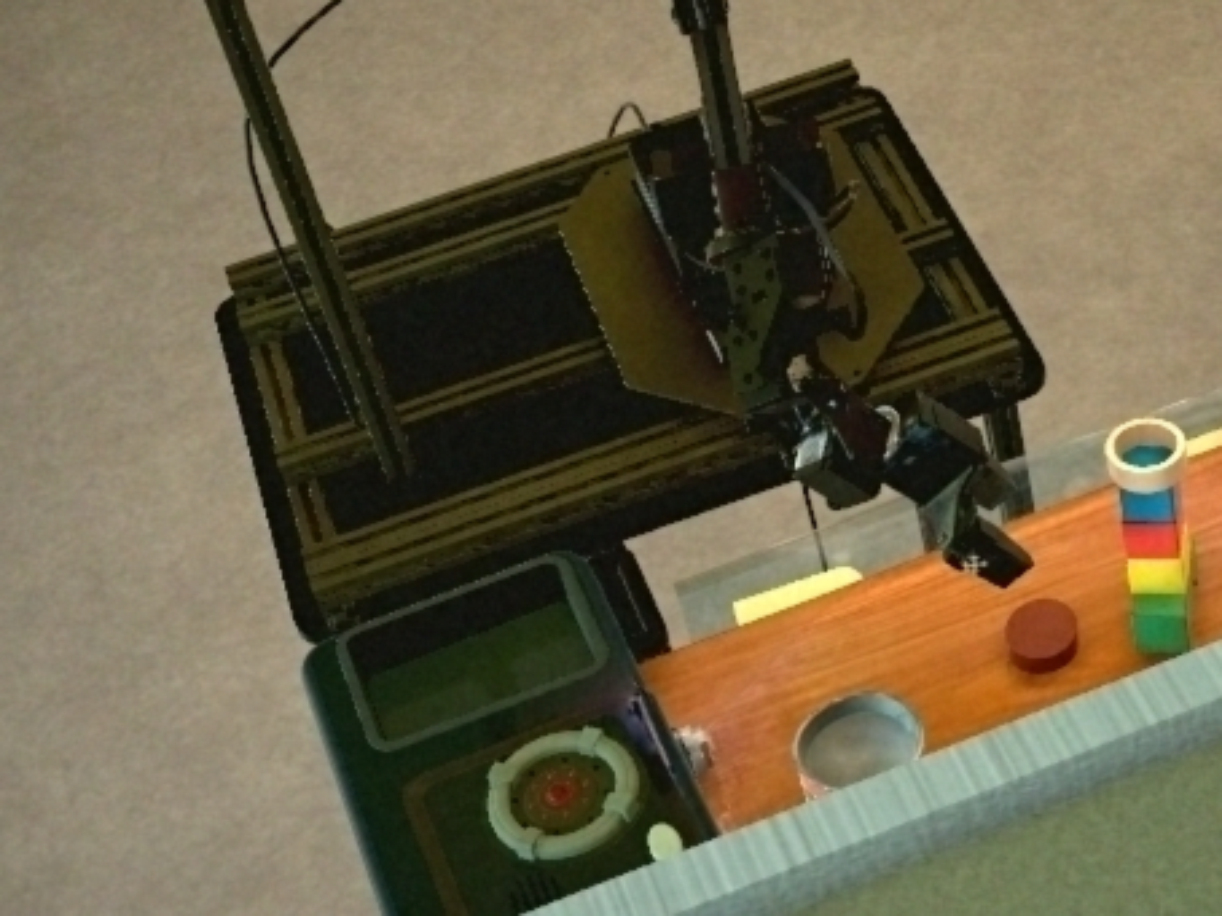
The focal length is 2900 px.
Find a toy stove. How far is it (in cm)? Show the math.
Position in the image: (533, 715)
Opposite edges: (341, 802), (649, 692)
Size in the image = √((649 − 341)² + (802 − 692)²) = 327 px
Actual size ≈ 17.8 cm
Depth = focal length × actual size ÷ size in the image = 2900 × 17.8 ÷ 327 = 157.9 cm
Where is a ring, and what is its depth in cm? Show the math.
Position in the image: (1161, 482)
Opposite edges: (1107, 456), (1187, 456)
Size in the image = 1187 − 1107 = 80 px
Actual size ≈ 4.2 cm
Depth = focal length × actual size ÷ size in the image = 2900 × 4.2 ÷ 80 = 152.2 cm
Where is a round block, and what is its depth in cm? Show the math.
Position in the image: (1038, 651)
Opposite edges: (1005, 636), (1079, 636)
Size in the image = 1079 − 1005 = 74 px
Actual size ≈ 4.2 cm
Depth = focal length × actual size ÷ size in the image = 2900 × 4.2 ÷ 74 = 164.6 cm
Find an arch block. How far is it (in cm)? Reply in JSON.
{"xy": [1150, 635], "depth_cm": 161.2}
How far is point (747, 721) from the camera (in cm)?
163.5
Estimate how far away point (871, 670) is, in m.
1.648
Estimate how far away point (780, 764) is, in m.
1.609
